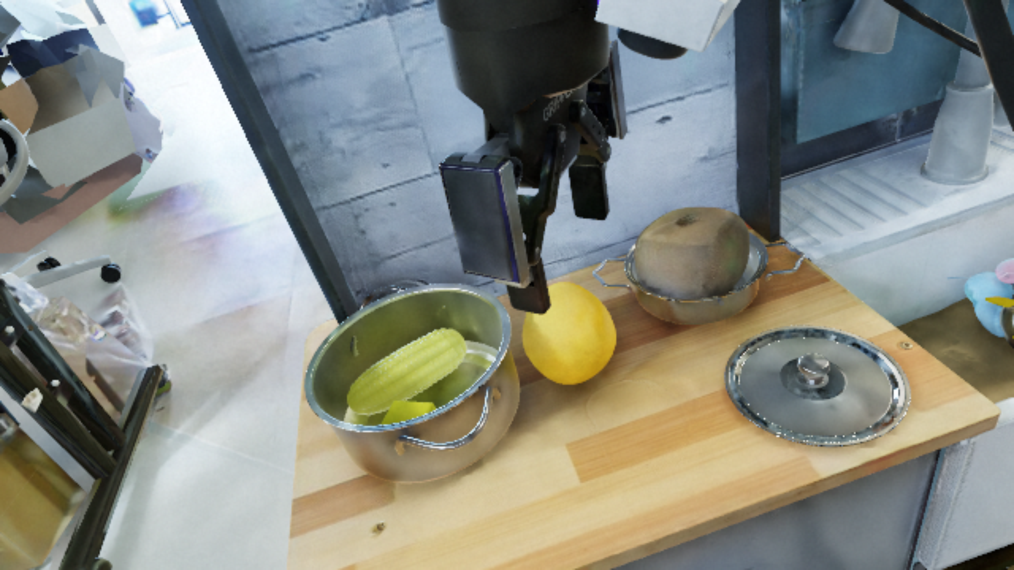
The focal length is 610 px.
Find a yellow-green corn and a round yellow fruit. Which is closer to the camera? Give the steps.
Yellow-green corn: pixel (434, 350), depth ≈ 42.4 cm
Round yellow fruit: pixel (556, 339), depth ≈ 38.0 cm
Comparison: 38.0 < 42.4
Closer: round yellow fruit
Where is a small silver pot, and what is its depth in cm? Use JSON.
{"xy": [672, 309], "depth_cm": 42.4}
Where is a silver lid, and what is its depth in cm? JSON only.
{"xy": [772, 380], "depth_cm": 37.0}
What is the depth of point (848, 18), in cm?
42.3
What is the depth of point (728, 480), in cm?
32.8
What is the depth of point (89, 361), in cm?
136.5
